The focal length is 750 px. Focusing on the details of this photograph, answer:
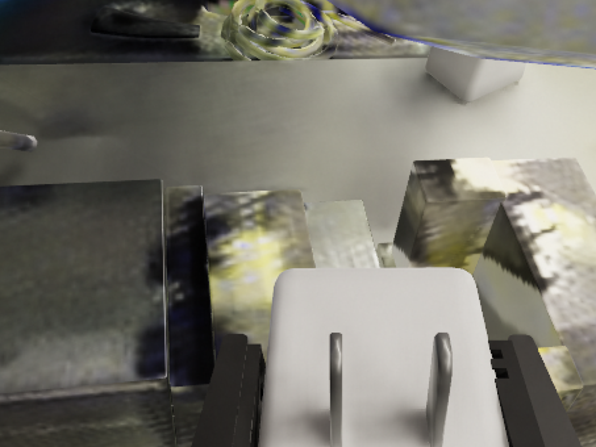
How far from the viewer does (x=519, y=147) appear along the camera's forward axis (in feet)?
1.095

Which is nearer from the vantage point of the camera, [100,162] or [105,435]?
[105,435]

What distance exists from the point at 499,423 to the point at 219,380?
0.038m

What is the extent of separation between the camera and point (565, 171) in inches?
9.52

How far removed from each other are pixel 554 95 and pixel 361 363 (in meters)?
0.293

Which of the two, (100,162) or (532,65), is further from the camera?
(532,65)

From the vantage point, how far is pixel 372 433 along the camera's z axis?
96 mm

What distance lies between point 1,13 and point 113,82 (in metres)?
0.096

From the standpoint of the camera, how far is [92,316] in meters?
0.192

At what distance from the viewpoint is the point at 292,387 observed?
4.04 inches

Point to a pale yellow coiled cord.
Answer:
(238, 9)

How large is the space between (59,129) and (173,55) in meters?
0.083

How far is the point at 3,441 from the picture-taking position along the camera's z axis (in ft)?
0.635

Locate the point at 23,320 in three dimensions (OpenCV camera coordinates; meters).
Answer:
(-0.069, 0.024, 0.190)

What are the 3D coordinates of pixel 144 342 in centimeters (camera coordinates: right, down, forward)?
(-3.8, 3.0, 18.8)

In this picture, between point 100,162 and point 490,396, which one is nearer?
point 490,396

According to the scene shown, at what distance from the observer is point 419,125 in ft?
1.113

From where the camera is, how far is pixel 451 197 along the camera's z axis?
0.228 m
